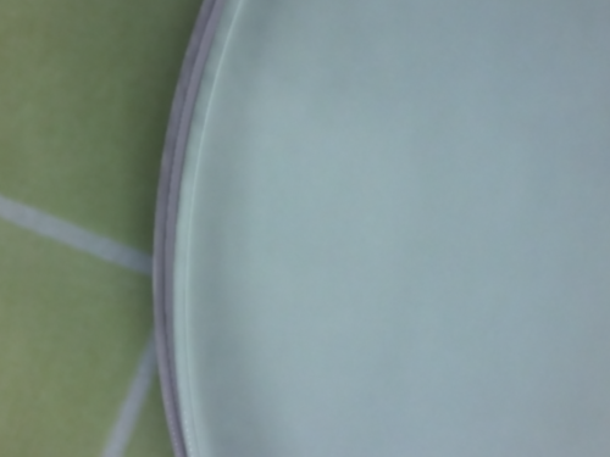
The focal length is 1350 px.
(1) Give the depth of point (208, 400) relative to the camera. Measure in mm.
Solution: 169 millimetres
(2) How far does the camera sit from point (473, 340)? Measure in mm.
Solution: 188 millimetres
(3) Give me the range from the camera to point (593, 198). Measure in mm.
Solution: 194 millimetres
